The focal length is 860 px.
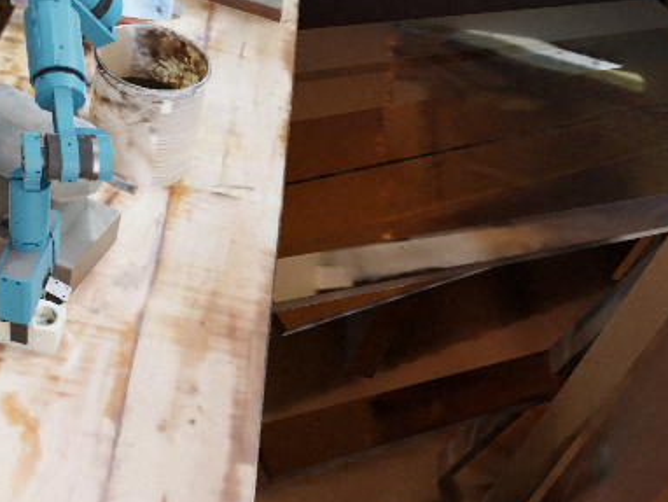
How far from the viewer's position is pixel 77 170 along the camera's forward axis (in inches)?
41.31

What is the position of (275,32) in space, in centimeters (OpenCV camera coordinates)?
(-14.0, -49.8, 206.2)

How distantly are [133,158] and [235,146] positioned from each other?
0.842 feet

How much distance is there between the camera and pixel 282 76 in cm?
194.3

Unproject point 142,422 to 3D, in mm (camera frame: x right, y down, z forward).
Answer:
(-276, 245, 1212)

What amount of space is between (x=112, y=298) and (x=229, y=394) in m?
0.247

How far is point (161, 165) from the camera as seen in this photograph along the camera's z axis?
5.062 ft

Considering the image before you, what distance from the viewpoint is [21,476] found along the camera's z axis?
110.2 centimetres

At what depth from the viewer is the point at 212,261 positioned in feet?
4.855

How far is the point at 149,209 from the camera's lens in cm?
152.6

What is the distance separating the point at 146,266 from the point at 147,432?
0.325m

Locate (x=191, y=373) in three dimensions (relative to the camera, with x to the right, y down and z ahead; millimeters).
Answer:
(-220, 187, 1299)

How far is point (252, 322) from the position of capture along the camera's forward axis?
1.407 metres

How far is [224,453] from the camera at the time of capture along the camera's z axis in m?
1.213

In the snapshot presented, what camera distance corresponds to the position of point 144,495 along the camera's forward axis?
1131 mm
